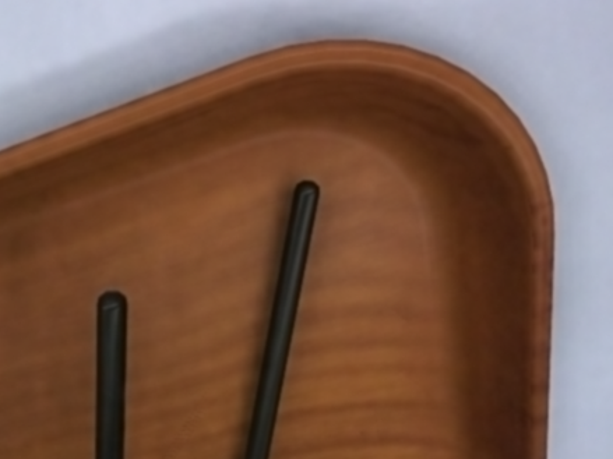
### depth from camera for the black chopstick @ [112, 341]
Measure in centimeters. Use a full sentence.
In this image, the depth of the black chopstick @ [112, 341] is roughly 5.7 cm.

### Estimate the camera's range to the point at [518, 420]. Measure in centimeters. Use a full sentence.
The camera sees the point at [518, 420] at a depth of 9.8 cm.

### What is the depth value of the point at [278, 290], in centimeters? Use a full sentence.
The camera sees the point at [278, 290] at a depth of 8.5 cm.

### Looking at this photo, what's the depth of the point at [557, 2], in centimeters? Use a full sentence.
In camera coordinates, the point at [557, 2] has a depth of 9.1 cm.

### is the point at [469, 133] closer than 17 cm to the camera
Yes

